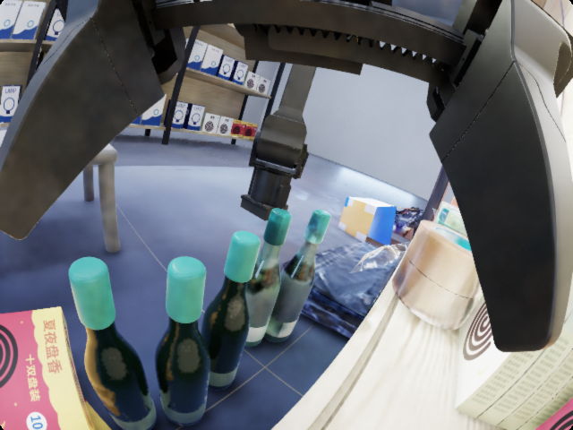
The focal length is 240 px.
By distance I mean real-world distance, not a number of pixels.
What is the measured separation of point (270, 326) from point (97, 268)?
9.54 inches

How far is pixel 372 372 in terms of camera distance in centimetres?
16.1

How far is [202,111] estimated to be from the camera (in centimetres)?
152.1

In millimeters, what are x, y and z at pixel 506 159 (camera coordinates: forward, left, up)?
(31, -40, 10)

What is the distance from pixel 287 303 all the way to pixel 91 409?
0.233 metres

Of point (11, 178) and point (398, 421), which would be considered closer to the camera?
point (11, 178)

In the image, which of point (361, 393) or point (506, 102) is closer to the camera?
point (506, 102)

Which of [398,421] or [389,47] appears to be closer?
[389,47]

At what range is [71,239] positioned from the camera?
0.324 m

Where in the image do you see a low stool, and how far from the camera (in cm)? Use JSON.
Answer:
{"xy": [106, 173], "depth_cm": 29.6}

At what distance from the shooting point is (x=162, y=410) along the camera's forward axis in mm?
161

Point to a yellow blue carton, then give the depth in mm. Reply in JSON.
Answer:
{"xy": [364, 214], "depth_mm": 746}

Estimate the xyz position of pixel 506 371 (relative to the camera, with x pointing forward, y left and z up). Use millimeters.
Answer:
(100, -161, -114)

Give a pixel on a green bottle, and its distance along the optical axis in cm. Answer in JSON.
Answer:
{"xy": [183, 393], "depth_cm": 12.7}

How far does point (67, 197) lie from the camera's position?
439mm

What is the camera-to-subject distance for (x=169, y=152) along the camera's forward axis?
1.185m

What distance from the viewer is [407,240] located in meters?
0.928

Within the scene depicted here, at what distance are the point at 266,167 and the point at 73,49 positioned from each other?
1.201ft

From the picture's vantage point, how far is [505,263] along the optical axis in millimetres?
27

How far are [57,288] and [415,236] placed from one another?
19.55 inches

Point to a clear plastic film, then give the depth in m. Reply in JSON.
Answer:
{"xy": [382, 256], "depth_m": 0.360}
